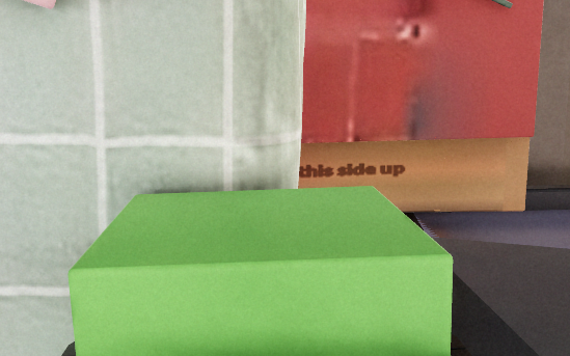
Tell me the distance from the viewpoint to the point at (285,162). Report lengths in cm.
19.7 centimetres or so.
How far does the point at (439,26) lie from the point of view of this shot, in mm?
539 millimetres from the camera.
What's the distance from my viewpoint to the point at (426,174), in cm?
58.1 centimetres or so.
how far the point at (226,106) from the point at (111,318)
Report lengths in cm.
Roughly 8.7 centimetres.
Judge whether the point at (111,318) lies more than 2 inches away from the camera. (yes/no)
Yes.
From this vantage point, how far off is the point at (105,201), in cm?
About 18.5 centimetres.
